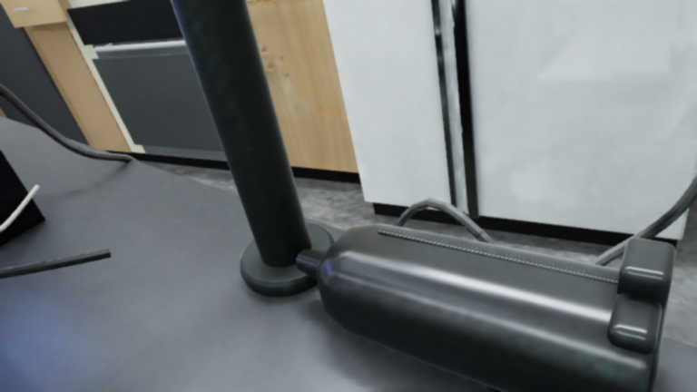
> What is the distance between the camera and the dark grey cylinder seen at 376,288 (centimetres)? Roughly is fine.
18 cm or so.
> At what distance from the camera does point 360,234 appear (centimetres)? Roughly is fine.
It's 20 cm away.
> I need to know: is point 391,82 nearer the camera than point 221,217 is?
No.
> Out of point 544,215 and point 593,321, which one is the farther away?
Point 544,215 is more distant.
> Range to point 574,377 (centimetres)? Roughly is fine.
I'd estimate 14 cm.
> distance from point 221,217 to the dark grey cylinder seen at 376,288 (centimetres)? Roughly is fine.
approx 16 cm
